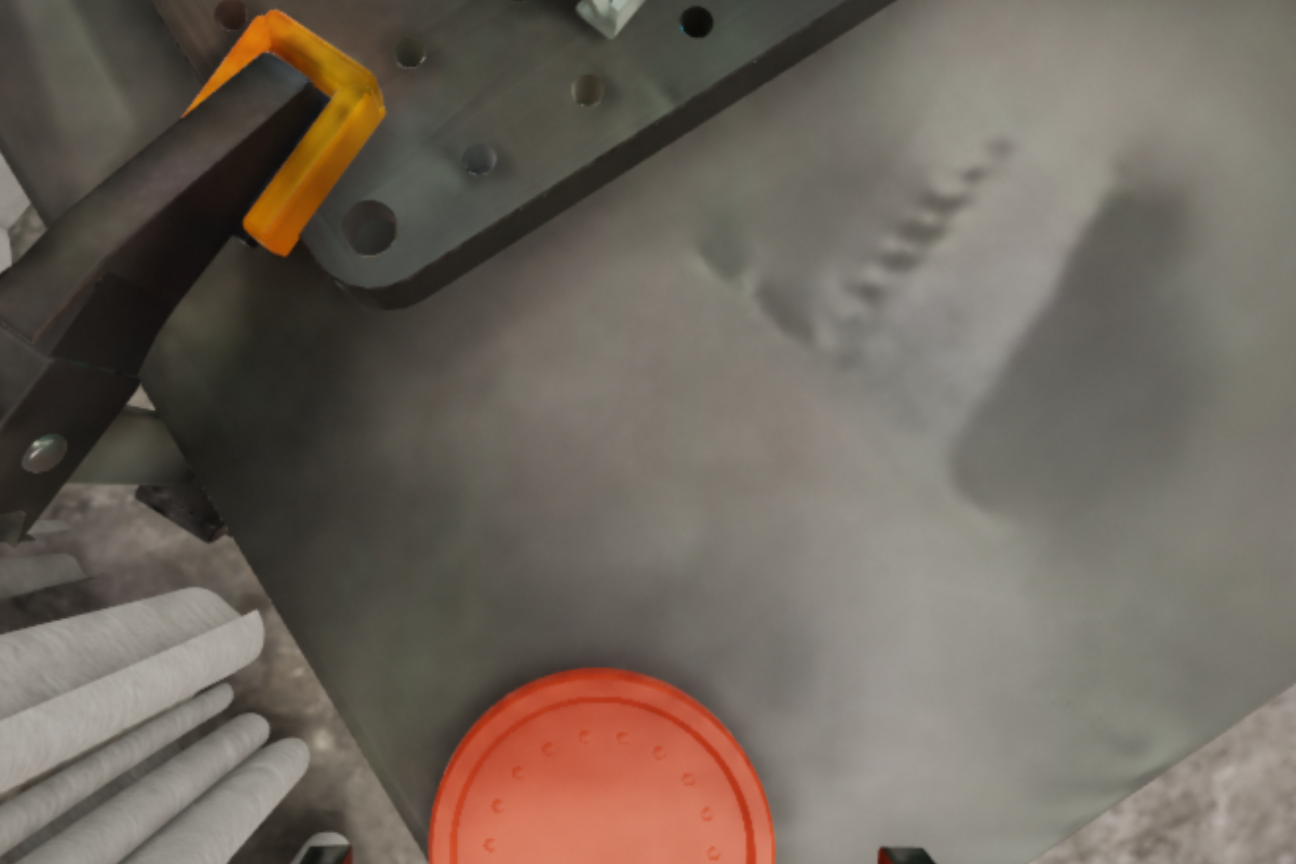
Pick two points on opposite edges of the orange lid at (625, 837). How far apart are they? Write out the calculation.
Actual span: about 6.8 cm
Edge pixels: (428, 837), (773, 837)
Span in the image = 773 - 428 = 345 px
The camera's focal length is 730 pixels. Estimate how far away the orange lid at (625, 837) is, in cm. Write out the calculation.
Depth = focal length * actual span / span in the image = 730 * 6.8 / 345 = 14.4 cm
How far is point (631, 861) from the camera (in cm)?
14.3
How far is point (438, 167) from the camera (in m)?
0.141
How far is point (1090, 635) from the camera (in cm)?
15.1
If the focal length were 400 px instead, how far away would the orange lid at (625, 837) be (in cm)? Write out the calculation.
Depth = focal length * actual span / span in the image = 400 * 6.8 / 345 = 7.9 cm
